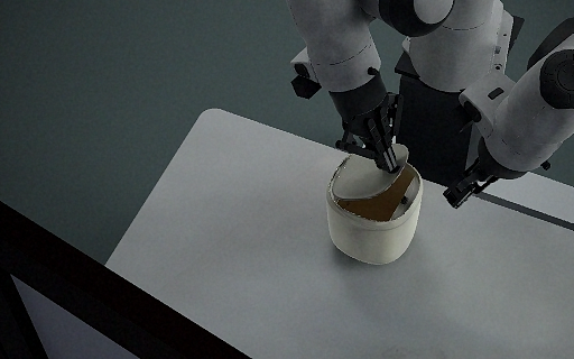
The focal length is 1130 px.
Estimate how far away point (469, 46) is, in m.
1.884
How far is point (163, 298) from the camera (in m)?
1.740
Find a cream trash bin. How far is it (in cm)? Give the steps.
Pixel: (367, 194)
Opposite edges: (327, 204), (420, 204)
Size in pixels = 420 - 327 = 93 px
True size ≈ 13.8 cm
Distance from the camera = focal length * true size / size in pixels = 1130 * 13.8 / 93 = 167.7 cm
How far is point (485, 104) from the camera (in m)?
1.391
